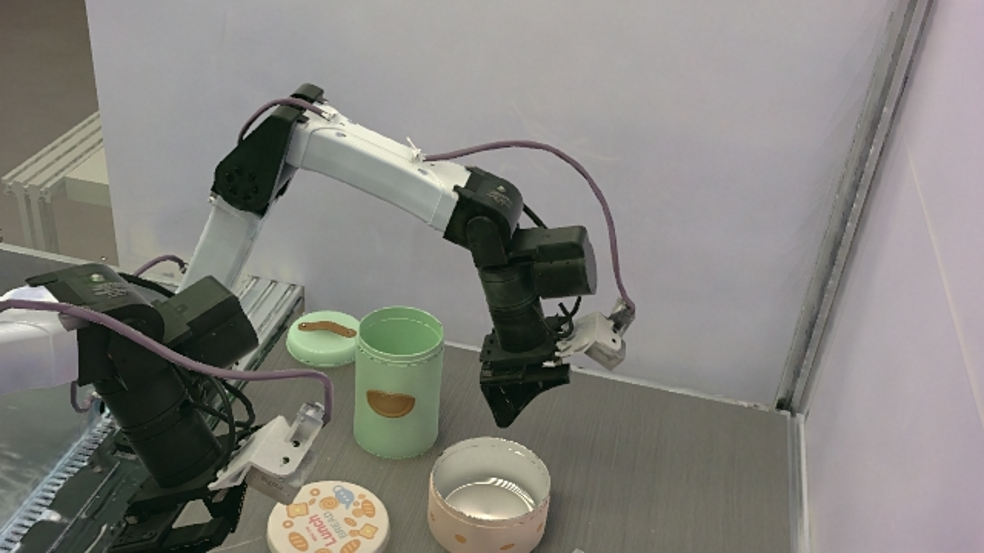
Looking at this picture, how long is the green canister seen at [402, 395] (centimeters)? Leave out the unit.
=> 19
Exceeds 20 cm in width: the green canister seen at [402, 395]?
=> No.
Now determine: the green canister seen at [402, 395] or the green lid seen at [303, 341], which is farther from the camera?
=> green lid
